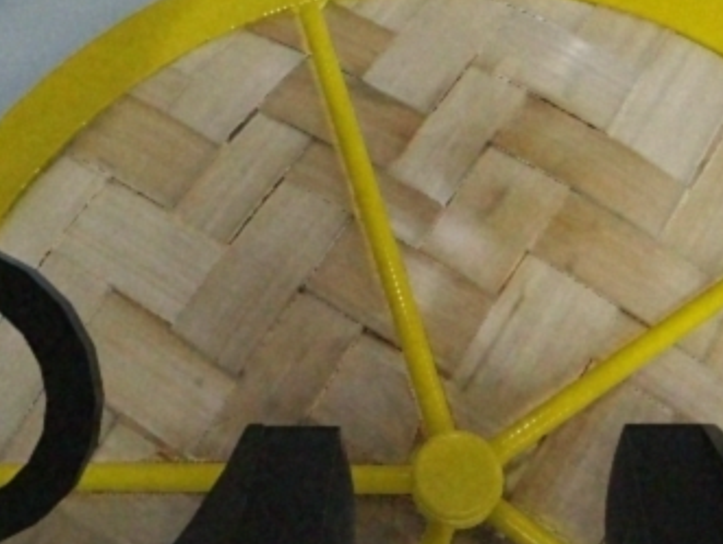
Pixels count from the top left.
I'd like the distance from the camera to point (385,265).
1: 0.166 m
2: 0.334 m

1

What depth would a depth sensor at the camera report for point (228,276)?
1: 0.328 m
2: 0.622 m
3: 0.173 m
4: 1.179 m

3

Find the depth of point (1,156).
1: 0.196 m
2: 0.314 m
3: 0.800 m
4: 0.501 m

1

What's farther from the viewpoint: point (204,531) or point (708,254)?
1: point (204,531)
2: point (708,254)

2

How far does the camera sit from point (654,22)?
1: 0.193 m
2: 0.292 m

1

